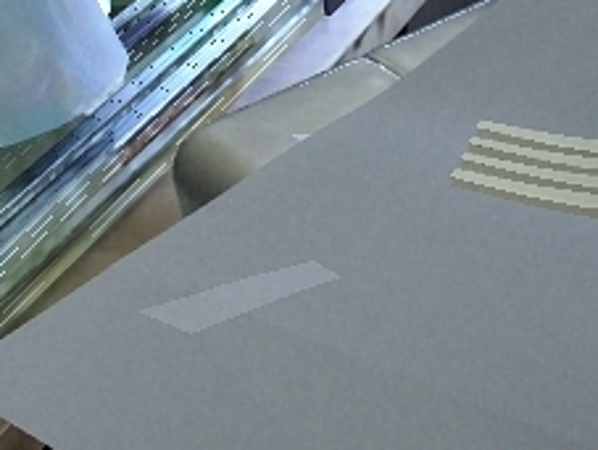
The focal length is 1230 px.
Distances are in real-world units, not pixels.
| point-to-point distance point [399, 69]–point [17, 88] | 359 millimetres |
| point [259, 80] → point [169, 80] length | 88 millimetres |
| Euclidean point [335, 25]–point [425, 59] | 529 millimetres |
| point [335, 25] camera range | 802 millimetres |
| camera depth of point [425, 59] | 282 millimetres |
